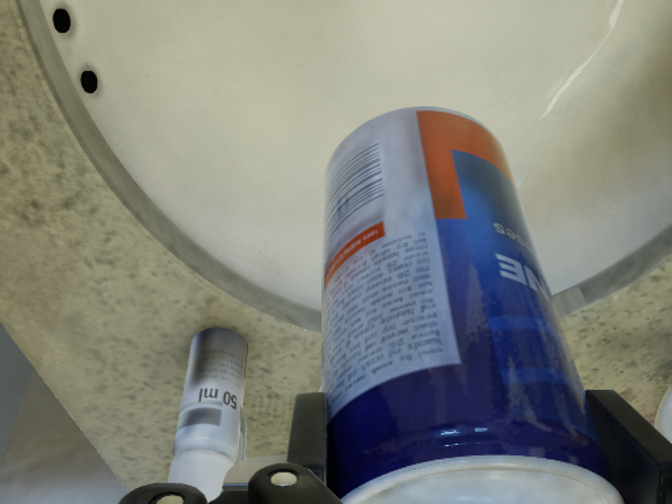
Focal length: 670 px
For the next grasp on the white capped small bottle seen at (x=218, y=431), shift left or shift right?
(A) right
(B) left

(B) left

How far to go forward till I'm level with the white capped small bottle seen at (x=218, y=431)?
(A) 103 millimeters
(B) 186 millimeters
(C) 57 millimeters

(B) 186 millimeters

